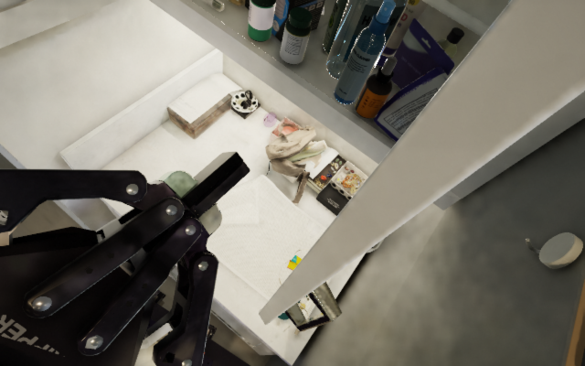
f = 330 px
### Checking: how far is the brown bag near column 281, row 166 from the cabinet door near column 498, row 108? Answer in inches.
38.9

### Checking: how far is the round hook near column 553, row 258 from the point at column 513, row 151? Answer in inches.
9.9

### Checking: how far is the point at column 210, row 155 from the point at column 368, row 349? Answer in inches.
32.7

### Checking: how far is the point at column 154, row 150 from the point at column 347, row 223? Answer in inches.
43.5

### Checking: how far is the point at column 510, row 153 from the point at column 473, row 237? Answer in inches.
5.5

